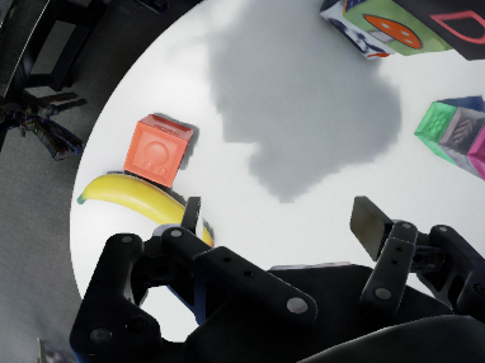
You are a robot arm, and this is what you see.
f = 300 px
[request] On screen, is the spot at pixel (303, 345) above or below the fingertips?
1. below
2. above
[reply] 1. below
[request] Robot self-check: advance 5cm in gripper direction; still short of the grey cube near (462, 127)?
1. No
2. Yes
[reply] 2. Yes
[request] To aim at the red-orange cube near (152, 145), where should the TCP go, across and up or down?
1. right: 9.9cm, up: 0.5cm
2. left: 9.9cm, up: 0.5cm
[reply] 2. left: 9.9cm, up: 0.5cm
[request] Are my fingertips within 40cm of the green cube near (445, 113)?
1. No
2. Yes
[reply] 2. Yes
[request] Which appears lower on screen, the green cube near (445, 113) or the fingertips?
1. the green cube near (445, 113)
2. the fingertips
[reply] 2. the fingertips
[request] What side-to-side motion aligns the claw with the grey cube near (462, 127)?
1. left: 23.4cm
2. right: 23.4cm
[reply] 2. right: 23.4cm
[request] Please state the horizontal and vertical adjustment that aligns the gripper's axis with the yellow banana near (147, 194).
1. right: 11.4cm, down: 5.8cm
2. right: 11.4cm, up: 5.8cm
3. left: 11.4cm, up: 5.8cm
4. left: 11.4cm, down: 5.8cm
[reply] 4. left: 11.4cm, down: 5.8cm
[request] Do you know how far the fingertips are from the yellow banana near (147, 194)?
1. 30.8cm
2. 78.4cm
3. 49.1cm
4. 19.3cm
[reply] 4. 19.3cm
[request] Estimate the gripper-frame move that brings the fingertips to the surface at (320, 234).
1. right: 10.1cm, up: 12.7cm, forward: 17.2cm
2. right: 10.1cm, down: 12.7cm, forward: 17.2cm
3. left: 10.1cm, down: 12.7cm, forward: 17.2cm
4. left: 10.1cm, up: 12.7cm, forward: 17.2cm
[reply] 2. right: 10.1cm, down: 12.7cm, forward: 17.2cm
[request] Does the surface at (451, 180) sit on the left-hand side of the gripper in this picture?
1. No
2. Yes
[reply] 1. No
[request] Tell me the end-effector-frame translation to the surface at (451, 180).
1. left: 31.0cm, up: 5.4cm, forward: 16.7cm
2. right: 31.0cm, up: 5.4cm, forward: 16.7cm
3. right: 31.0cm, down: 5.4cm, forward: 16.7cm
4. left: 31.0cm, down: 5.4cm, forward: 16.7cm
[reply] 3. right: 31.0cm, down: 5.4cm, forward: 16.7cm
